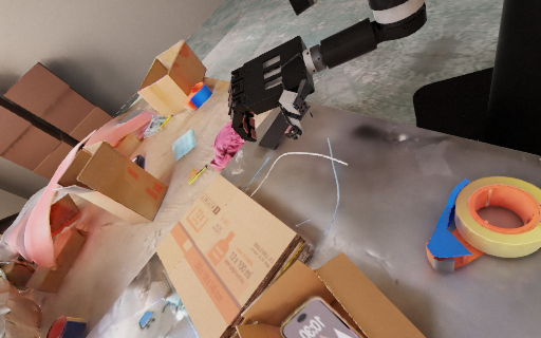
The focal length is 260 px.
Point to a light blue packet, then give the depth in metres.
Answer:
(188, 136), 1.167 metres

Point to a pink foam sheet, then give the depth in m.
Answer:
(38, 236), 1.025 m

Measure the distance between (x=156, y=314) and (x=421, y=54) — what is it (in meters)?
2.067

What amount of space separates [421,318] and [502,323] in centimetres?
10.0

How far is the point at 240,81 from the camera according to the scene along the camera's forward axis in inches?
20.49

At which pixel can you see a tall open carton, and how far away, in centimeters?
(134, 188), 91.1 centimeters

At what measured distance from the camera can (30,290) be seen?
1141 mm

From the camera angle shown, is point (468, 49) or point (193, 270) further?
point (468, 49)

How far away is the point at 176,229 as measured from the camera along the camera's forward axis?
658mm

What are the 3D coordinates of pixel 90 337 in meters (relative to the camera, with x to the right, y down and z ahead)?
(-0.523, 0.489, 0.741)

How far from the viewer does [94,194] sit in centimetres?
84.0

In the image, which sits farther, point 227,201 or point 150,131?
point 150,131

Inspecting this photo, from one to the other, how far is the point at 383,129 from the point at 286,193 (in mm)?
288

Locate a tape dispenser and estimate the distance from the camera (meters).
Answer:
(452, 250), 0.375 meters

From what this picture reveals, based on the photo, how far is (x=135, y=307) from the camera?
2.345ft

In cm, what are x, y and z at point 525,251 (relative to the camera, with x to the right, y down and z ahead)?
(36.4, 11.8, 36.4)

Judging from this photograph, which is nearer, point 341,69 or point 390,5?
point 390,5

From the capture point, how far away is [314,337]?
37.9cm

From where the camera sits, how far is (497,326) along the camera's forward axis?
356mm

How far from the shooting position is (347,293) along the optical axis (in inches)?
13.40

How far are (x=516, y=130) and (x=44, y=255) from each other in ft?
5.444
